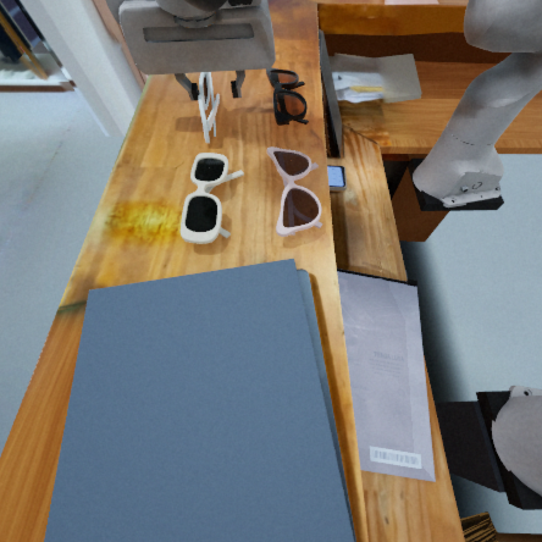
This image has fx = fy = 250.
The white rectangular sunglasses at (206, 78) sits 50.1 cm from the camera.
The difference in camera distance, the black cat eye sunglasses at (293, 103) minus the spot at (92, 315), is 17.1 cm.
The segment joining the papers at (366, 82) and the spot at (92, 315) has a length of 107.7 cm.
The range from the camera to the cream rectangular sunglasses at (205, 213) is 33.9 cm.
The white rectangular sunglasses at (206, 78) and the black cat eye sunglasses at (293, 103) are 17.2 cm apart.
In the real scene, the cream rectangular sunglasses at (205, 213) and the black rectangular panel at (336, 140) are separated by 55.7 cm, point to point.
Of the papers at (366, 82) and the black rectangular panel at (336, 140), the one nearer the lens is the black rectangular panel.
